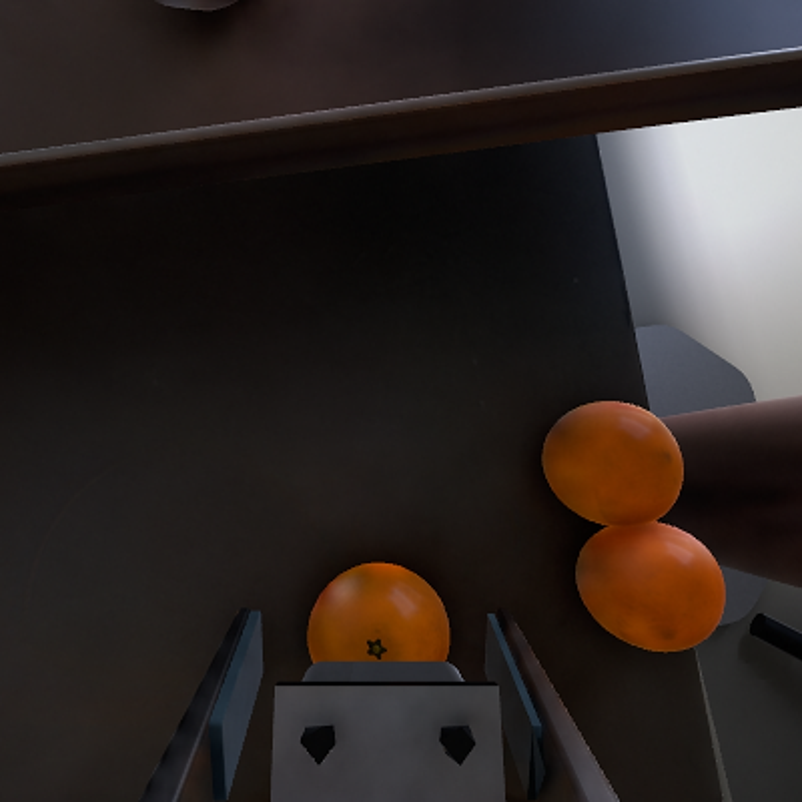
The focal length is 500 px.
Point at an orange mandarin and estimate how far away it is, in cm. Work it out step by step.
Position in the image: (658, 570)
Edges: (650, 523), (650, 649)
Size in pixels = 649 - 523 = 126 px
True size ≈ 3.9 cm
Depth = focal length * true size / size in pixels = 500 * 3.9 / 126 = 15.5 cm
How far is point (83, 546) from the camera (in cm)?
18.9
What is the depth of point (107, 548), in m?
0.189
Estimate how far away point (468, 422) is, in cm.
19.5
